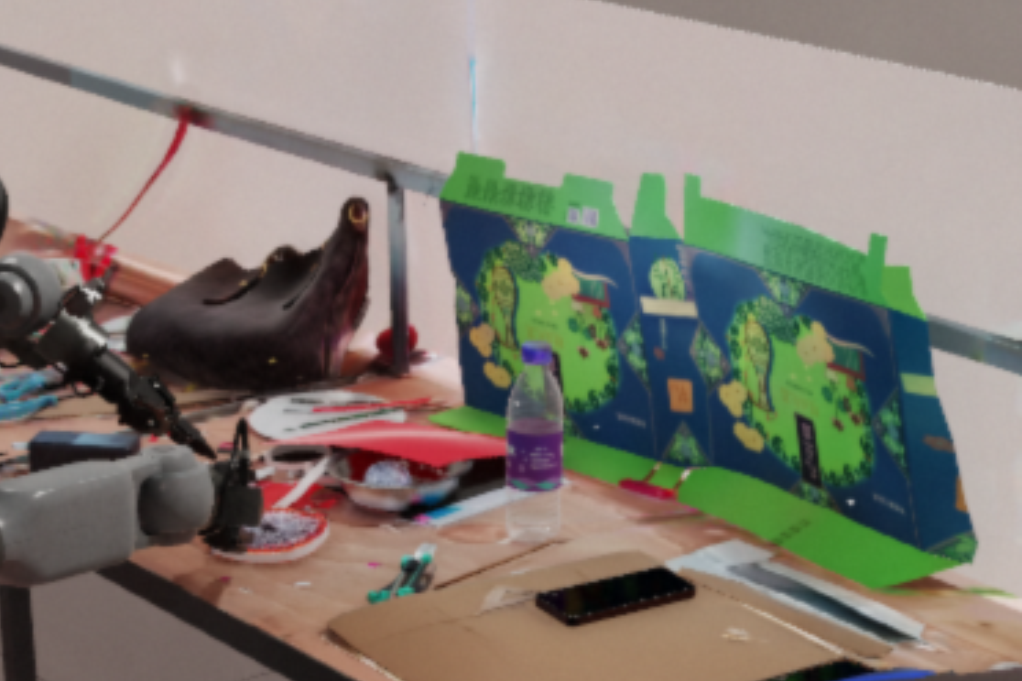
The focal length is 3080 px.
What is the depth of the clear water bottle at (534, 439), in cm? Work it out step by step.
True span ≈ 20.0 cm
Edges: (534, 365), (534, 540)
Apparent span = 540 - 365 = 175 px
Distance from the camera = focal length × true span / apparent span = 3080 × 20.0 / 175 = 352.0 cm
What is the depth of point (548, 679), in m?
3.088
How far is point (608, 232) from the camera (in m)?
3.577
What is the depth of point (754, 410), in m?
3.491
